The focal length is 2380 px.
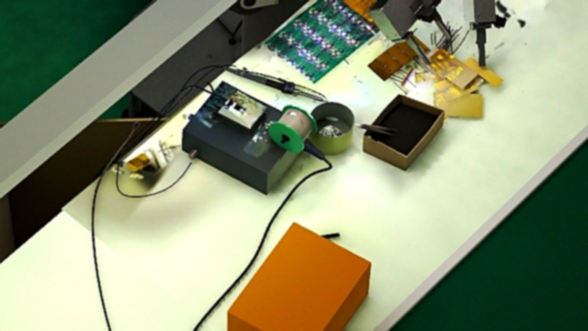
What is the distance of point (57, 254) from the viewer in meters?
4.476

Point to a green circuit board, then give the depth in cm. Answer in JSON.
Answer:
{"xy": [282, 44], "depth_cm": 476.8}

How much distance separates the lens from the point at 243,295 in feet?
14.120

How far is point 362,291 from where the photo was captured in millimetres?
4386

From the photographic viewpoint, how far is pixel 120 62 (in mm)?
4023

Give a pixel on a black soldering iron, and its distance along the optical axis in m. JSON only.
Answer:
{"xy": [287, 85], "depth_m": 4.687}

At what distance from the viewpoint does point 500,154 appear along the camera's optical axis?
4.631 m

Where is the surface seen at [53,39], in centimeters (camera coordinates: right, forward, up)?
(-58.2, 576.2, 30.4)

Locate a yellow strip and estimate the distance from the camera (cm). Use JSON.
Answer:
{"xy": [467, 74], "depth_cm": 471.9}

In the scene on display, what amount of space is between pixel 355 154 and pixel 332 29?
305 millimetres

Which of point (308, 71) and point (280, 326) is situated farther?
point (308, 71)

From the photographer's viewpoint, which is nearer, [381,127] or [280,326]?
[280,326]

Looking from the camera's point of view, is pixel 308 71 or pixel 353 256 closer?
pixel 353 256

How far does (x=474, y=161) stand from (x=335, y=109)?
0.288m

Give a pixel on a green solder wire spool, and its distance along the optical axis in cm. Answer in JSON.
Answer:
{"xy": [288, 122], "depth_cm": 448.8}

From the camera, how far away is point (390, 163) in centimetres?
460.6

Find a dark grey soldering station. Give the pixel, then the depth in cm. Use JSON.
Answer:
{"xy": [237, 136], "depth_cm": 455.2}

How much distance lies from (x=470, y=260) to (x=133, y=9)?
5.287 ft

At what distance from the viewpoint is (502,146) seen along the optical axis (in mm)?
4642

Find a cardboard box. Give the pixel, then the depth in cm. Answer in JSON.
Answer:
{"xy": [415, 130], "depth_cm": 462.0}

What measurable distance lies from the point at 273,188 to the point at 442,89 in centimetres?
40.8

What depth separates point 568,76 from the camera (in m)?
4.744

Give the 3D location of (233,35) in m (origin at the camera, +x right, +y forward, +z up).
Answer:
(-0.133, 5.271, 0.288)
